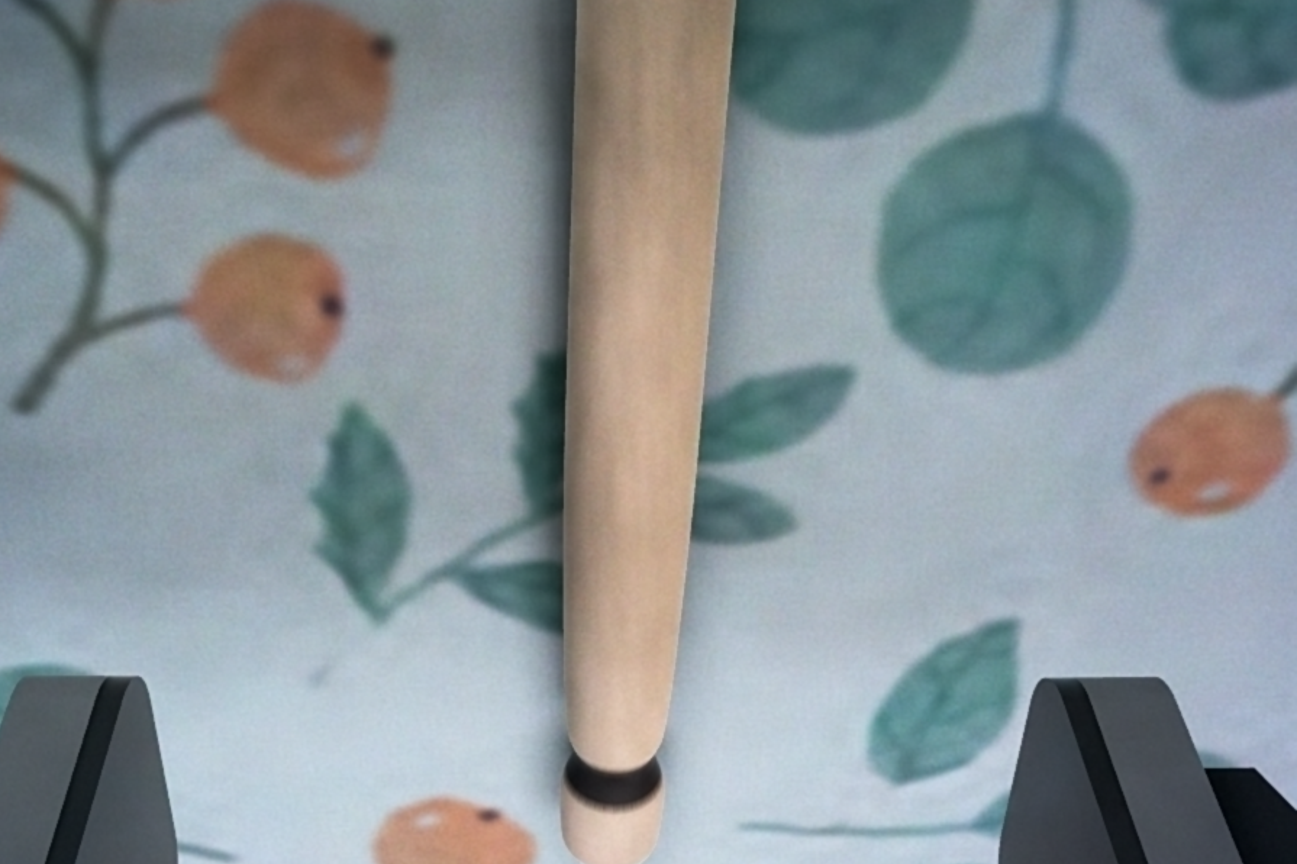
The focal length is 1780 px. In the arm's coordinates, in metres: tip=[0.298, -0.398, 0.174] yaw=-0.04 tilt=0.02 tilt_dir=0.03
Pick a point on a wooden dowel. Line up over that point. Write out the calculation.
Wooden dowel: pixel (642, 366)
Going straight down, the gripper lands at: (551, 64)
Offset right in the image ≈ 0.010 m
Offset up in the image ≈ -0.030 m
Image right, in the arm's axes = (cos(yaw), sin(yaw)) = (cos(-0.04), sin(-0.04)) = (0.999, -0.040)
Image up, in the arm's axes = (-sin(yaw), cos(yaw)) = (0.040, 0.999)
Move = offset right * image right + offset up * image up = 0.010 * (0.999, -0.040) + (-0.030) * (0.040, 0.999) = (0.009, -0.030) m
Target = tip + move = (0.298, -0.398) + (0.009, -0.030) = (0.307, -0.428) m
Length of the move = sqrt(0.009^2 + (-0.030)^2) = 0.031 m
Lined up before the move (within 0.02 m)? 0.031 >= 0.02, so no
